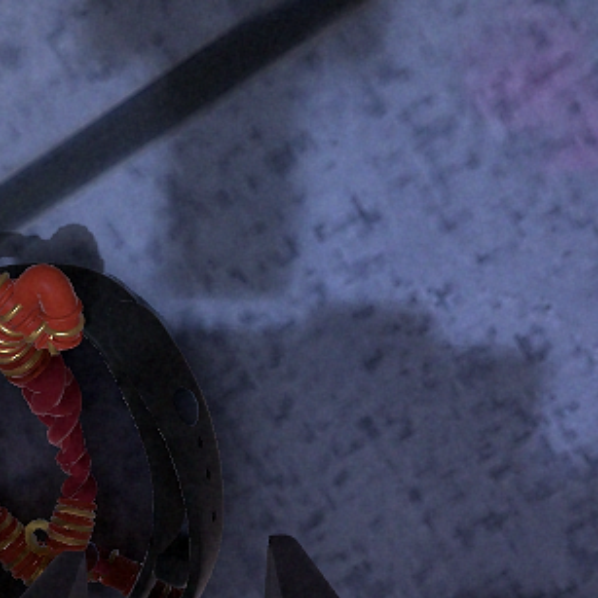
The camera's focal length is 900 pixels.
pointing at the point at 392,593: required horizontal and vertical move
A) 36 mm to the left, 33 mm down
B) 36 mm to the left, 33 mm up
C) 36 mm to the right, 33 mm up
D) 36 mm to the right, 33 mm down
=> D) 36 mm to the right, 33 mm down
In the approach direction, what's the distance between the fingertips and the point at 392,593?
A) 31 mm
B) 16 mm
=> A) 31 mm
how far in front of the tool tip is the point at 484,431, along the approach
A) 38 mm
B) 123 mm
C) 69 mm
=> A) 38 mm
How far left or right should I steer the arm to line up with the point at 484,431?
A) 50 mm to the left
B) 50 mm to the right
=> B) 50 mm to the right
